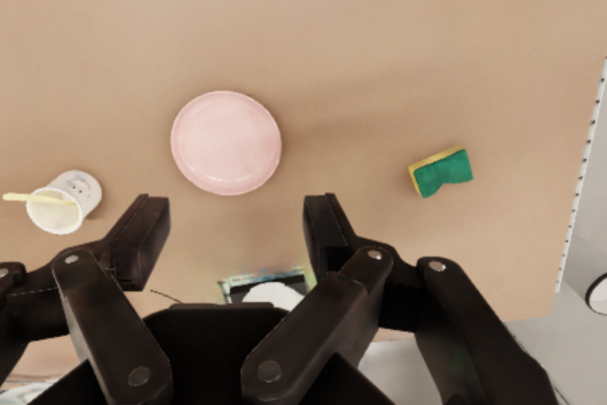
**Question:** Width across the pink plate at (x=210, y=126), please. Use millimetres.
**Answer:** 199 mm

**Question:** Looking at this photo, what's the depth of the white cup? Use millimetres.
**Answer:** 585 mm

